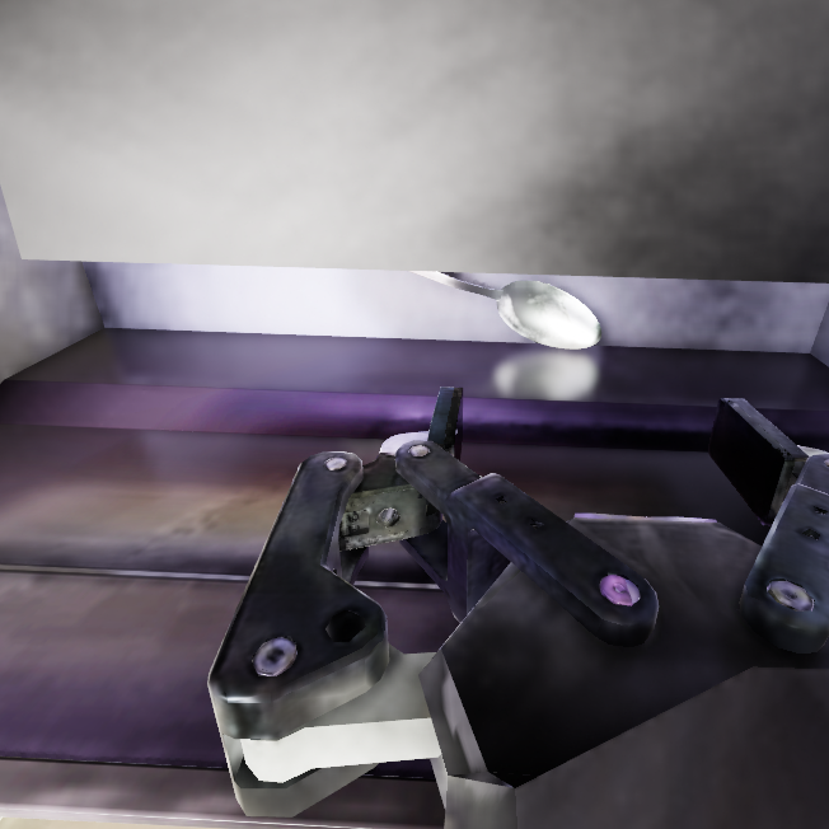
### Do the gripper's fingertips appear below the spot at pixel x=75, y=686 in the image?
No.

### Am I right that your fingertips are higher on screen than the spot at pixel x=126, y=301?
No.

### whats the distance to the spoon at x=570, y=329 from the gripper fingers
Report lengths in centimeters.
About 11.2 cm straight-line.

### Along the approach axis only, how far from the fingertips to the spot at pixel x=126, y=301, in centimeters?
About 11.8 cm along the axis.

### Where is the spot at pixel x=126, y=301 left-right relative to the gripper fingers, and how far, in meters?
Just about 0.248 m left.

